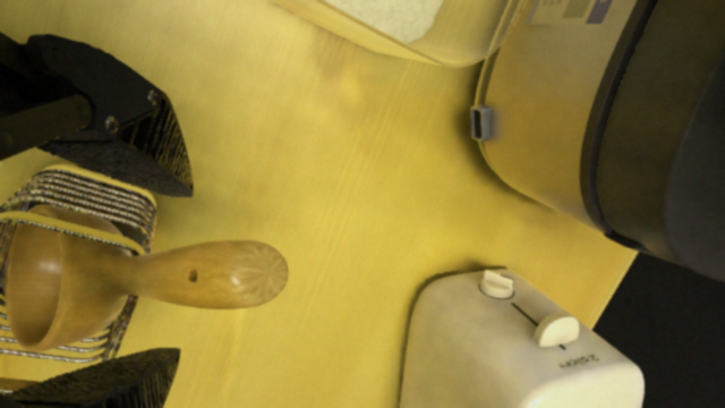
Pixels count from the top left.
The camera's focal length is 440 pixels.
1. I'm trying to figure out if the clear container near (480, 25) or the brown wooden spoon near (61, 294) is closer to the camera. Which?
The brown wooden spoon.
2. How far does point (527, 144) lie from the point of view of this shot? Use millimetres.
296 millimetres.
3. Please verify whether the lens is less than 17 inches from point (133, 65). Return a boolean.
True
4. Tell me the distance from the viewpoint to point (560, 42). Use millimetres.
271 millimetres.
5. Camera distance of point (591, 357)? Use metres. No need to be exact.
0.33 metres.
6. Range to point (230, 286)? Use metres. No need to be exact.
0.17 metres.
